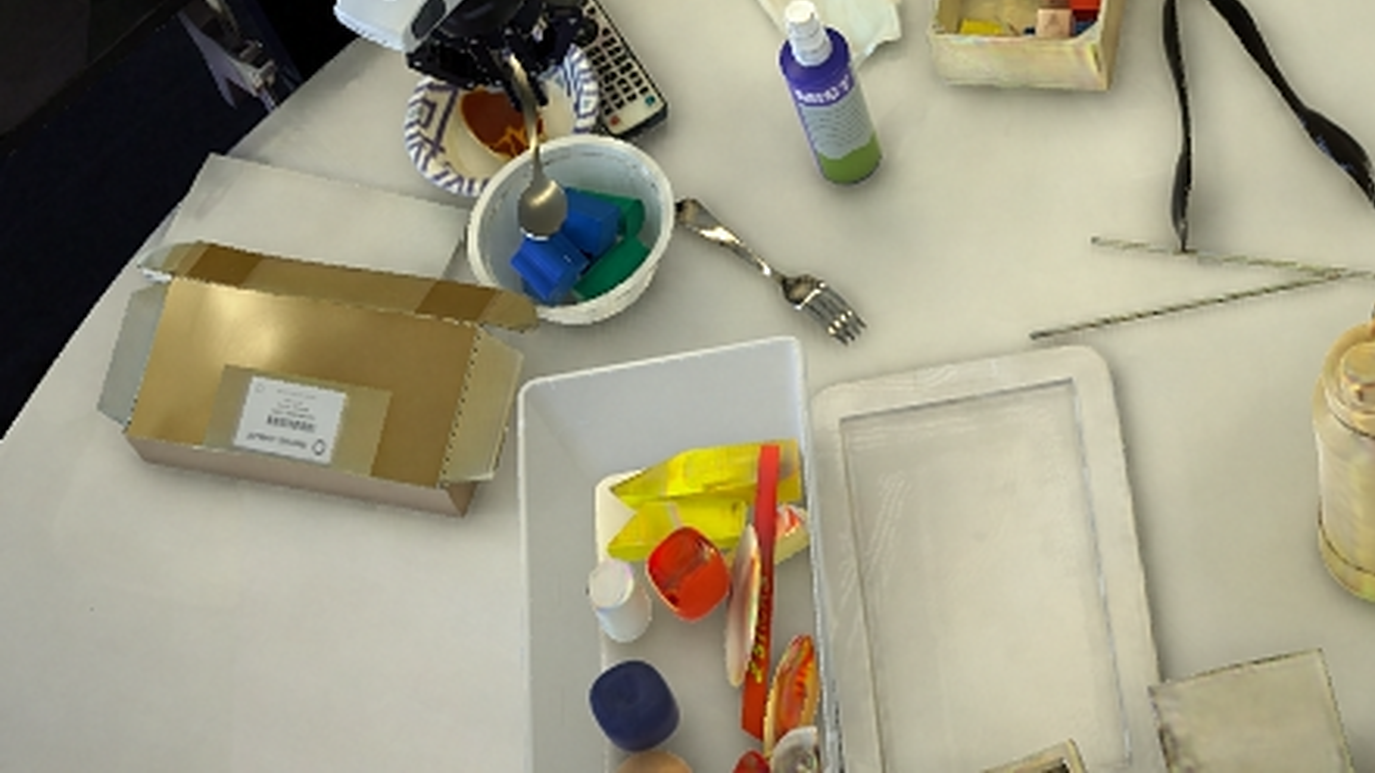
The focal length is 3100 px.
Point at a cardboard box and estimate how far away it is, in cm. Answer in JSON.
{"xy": [260, 375], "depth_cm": 222.2}
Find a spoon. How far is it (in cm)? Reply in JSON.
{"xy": [550, 204], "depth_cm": 220.6}
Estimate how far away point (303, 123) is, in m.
2.429
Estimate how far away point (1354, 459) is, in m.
1.904
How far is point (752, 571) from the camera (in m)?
2.101
